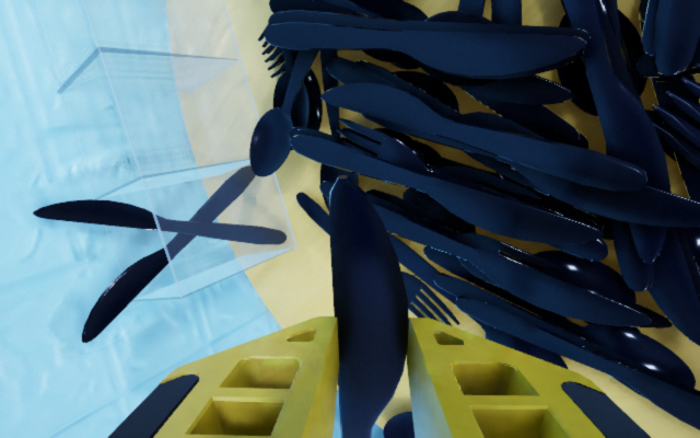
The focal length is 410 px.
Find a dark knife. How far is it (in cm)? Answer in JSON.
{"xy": [374, 287], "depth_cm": 8.5}
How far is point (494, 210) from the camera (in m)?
0.187
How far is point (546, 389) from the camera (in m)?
0.062
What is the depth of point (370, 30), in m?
0.196
